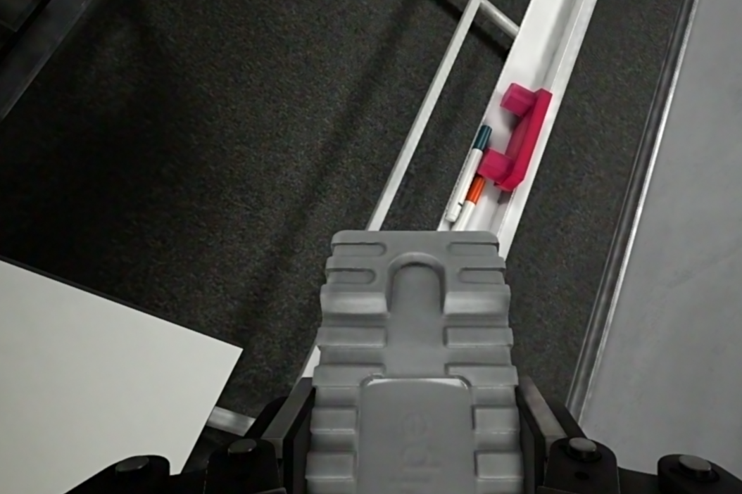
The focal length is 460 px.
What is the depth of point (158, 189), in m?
1.005
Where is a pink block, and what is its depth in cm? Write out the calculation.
Location: (524, 143)
Endpoints: (495, 187), (530, 90)
Apparent size = √((530 − 495)² + (187 − 90)²) = 103 px
True size ≈ 13.5 cm
Depth = focal length × true size ÷ apparent size = 460 × 13.5 ÷ 103 = 60.3 cm
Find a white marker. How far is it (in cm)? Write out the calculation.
Location: (464, 181)
Endpoints: (449, 220), (478, 149)
Apparent size = √((478 − 449)² + (220 − 149)²) = 77 px
True size ≈ 10.2 cm
Depth = focal length × true size ÷ apparent size = 460 × 10.2 ÷ 77 = 60.9 cm
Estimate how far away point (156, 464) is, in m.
0.088
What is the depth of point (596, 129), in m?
1.708
